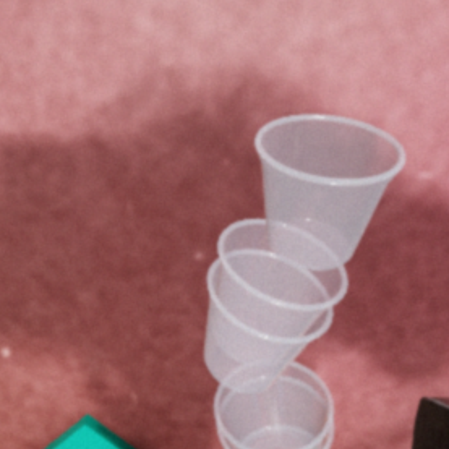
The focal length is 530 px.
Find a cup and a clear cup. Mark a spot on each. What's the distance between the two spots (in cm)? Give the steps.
Cup: pixel (243, 370), depth ≈ 16.8 cm
Clear cup: pixel (337, 205), depth ≈ 13.9 cm
Difference across the image ≈ 5.7 cm
Depth difference = 16.8 - 13.9 = 2.9 cm
Total distance = √(difference across the image² + depth difference²) = √(5.7² + 2.9²) = 6.4 cm
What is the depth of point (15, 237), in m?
0.190
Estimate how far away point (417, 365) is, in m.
0.200
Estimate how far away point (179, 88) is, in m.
0.166
